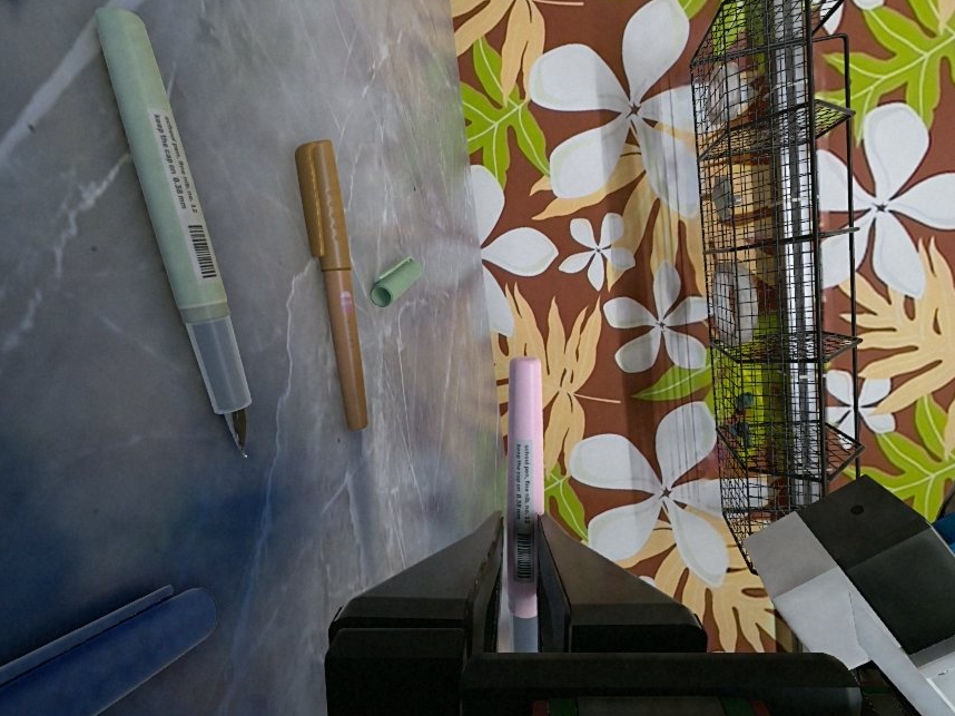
Right now, the black wire basket @ x=824, y=479 is 36.4 centimetres from the gripper tips.
Lining up the fingers on the brown pen @ x=316, y=213 means moving them 9.1 centimetres left and 11.1 centimetres up.
The distance between the lens and the brown pen @ x=316, y=213 is 18.5 centimetres.
